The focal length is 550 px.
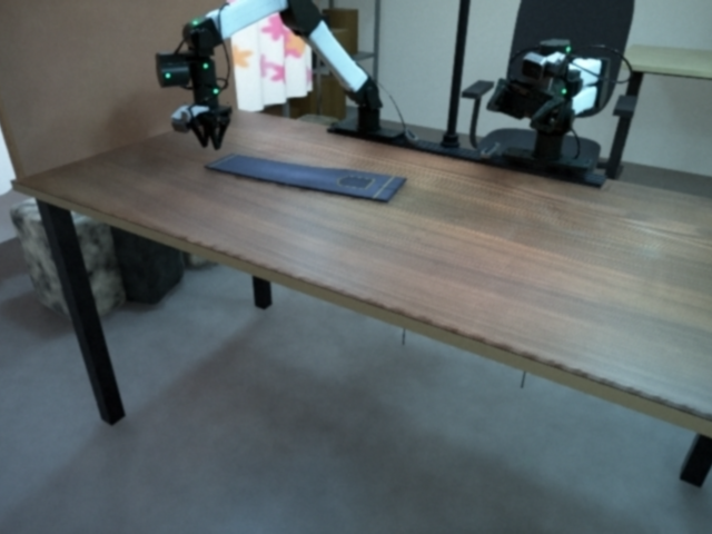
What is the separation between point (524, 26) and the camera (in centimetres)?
240.0

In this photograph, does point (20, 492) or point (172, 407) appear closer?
point (20, 492)

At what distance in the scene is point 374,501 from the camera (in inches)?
54.30

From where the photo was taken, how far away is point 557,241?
39.85 inches

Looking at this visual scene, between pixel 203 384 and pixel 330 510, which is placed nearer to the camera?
pixel 330 510

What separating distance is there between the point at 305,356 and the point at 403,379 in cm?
34.3

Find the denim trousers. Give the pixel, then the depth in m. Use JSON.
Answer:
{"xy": [284, 176], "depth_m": 1.255}

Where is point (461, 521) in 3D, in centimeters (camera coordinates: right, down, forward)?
(25.6, 61.9, 133.7)

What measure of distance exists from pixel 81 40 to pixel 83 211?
456 millimetres

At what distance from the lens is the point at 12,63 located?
1.164m

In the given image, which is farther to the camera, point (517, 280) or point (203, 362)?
point (203, 362)

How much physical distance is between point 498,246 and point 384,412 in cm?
82.4

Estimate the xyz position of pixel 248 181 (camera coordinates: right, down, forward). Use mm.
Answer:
(-246, -195, 1247)

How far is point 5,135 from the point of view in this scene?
46.41 inches

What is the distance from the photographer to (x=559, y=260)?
95.1 cm

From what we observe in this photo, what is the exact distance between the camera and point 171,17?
148.3 centimetres

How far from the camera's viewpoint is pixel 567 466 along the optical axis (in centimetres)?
148.7

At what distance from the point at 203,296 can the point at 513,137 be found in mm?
1510
